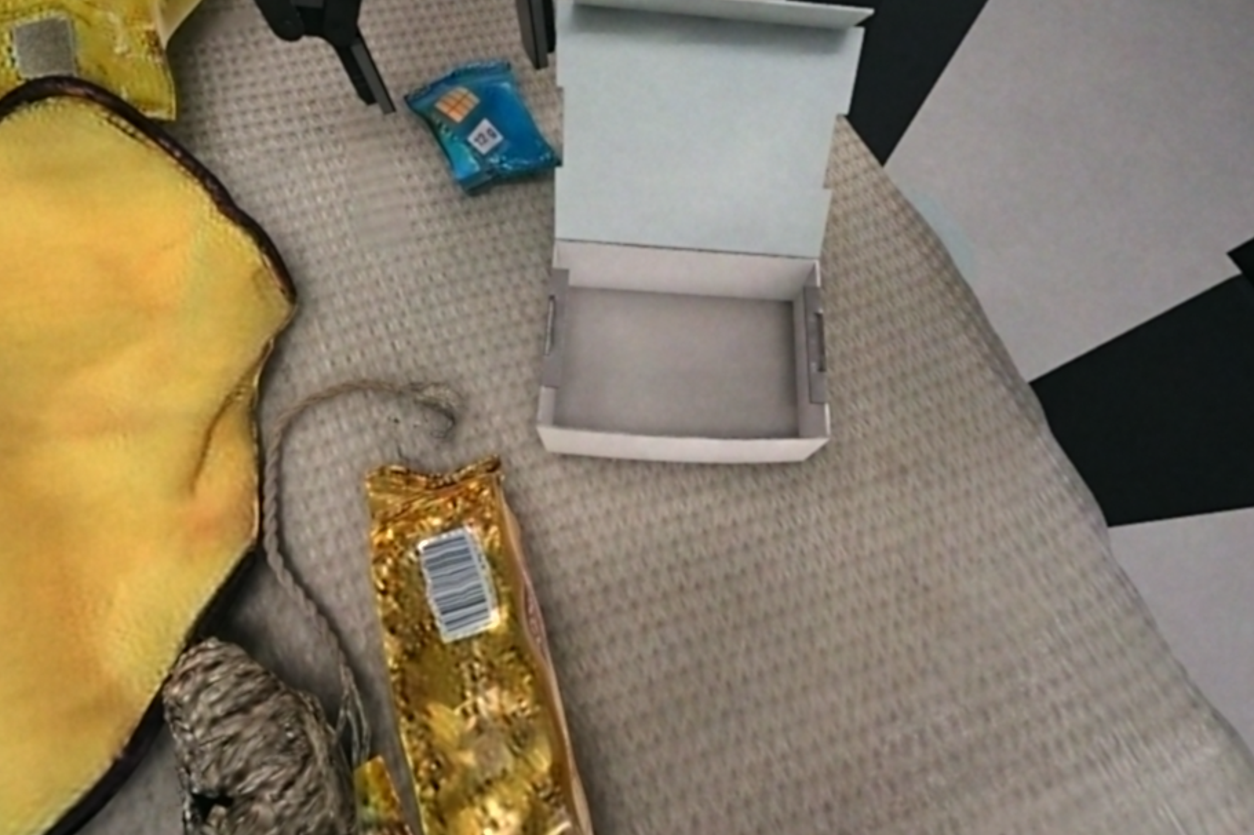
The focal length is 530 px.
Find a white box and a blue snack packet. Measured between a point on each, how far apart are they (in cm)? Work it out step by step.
White box: at (714, 152), depth ≈ 23.8 cm
Blue snack packet: at (484, 153), depth ≈ 29.7 cm
Difference in the image plane ≈ 12.6 cm
Depth difference = 29.7 − 23.8 = 5.9 cm
Straight-line distance = √(difference in the image plane² + depth difference²) = √(12.6² + 5.9²) = 13.9 cm
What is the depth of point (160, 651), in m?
0.21
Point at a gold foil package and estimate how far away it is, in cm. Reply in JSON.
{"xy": [474, 600], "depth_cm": 19.1}
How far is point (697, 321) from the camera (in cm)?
28.6
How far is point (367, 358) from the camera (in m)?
0.27
